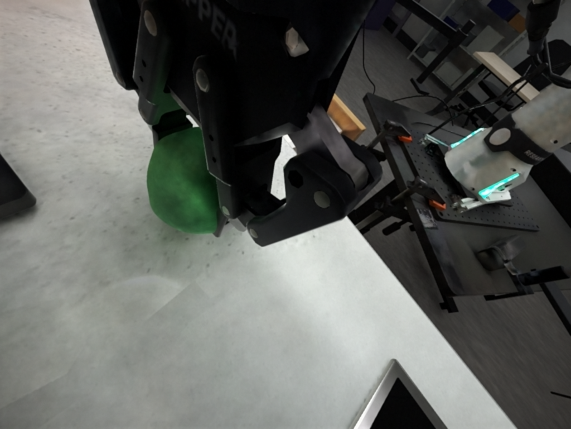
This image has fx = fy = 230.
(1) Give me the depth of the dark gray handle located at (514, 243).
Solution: around 525 mm
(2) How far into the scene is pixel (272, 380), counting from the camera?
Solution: around 155 mm
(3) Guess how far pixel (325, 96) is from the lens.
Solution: around 68 mm
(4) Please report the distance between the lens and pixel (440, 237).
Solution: around 485 mm
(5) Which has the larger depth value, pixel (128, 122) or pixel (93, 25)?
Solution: pixel (93, 25)
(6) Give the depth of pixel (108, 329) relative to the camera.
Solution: around 135 mm
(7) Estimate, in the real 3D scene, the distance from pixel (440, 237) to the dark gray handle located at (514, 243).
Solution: around 205 mm
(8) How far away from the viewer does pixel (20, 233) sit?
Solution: around 141 mm
